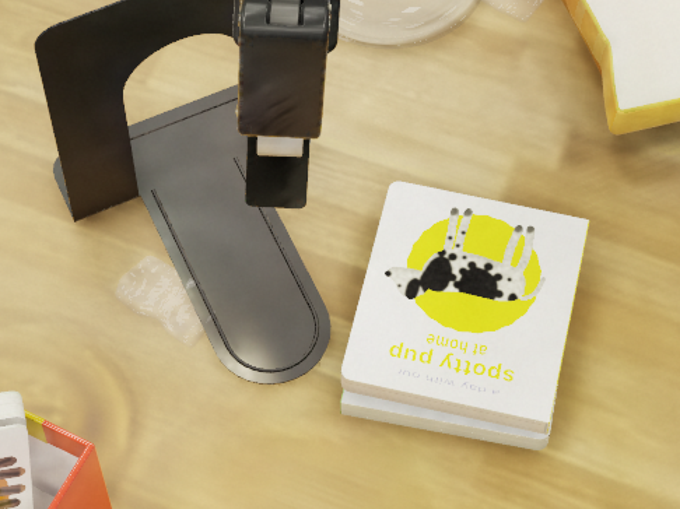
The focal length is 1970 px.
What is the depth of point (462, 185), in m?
0.903
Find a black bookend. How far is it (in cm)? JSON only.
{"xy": [207, 161], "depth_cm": 90.5}
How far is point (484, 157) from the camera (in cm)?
91.2
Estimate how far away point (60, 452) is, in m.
0.750
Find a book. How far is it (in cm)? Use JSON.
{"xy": [466, 318], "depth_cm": 83.9}
